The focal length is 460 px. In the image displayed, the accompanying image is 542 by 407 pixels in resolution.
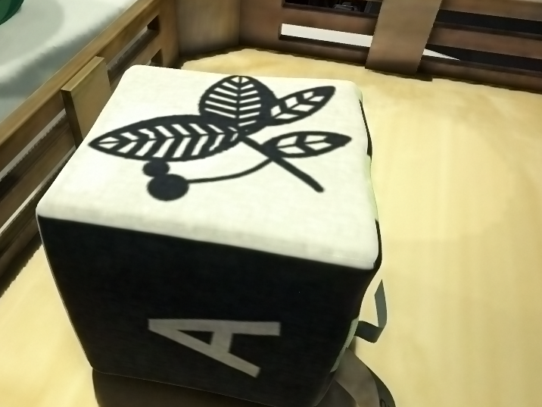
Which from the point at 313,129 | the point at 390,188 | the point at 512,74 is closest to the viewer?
the point at 313,129

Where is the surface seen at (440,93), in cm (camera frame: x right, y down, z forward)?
(9.7, -6.4, 29.2)

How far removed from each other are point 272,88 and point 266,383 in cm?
8.7

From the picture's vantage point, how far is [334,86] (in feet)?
0.47

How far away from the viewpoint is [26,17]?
347mm

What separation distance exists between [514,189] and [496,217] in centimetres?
2.3

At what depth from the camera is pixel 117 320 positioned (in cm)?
11.7

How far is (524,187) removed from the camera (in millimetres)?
236

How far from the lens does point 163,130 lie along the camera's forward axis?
120mm

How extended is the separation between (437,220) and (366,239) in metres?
0.13

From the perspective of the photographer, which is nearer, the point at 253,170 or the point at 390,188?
the point at 253,170

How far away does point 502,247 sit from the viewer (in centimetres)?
20.7

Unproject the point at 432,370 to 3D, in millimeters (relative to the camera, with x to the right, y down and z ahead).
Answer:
(54, 58, 163)

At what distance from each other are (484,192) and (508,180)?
1.7cm

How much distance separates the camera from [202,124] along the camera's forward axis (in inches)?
4.89

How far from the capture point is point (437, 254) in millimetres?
201

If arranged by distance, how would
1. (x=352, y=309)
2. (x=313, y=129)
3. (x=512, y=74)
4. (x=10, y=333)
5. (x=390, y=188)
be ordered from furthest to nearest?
(x=512, y=74) → (x=390, y=188) → (x=10, y=333) → (x=313, y=129) → (x=352, y=309)

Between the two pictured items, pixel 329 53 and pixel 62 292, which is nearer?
pixel 62 292

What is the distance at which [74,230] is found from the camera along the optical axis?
9.5cm

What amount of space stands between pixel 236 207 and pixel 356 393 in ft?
0.21

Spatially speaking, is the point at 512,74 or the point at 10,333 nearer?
the point at 10,333

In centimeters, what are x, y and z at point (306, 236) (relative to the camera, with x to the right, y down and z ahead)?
(0.7, 0.7, 9.5)

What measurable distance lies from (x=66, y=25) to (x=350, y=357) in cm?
33.6
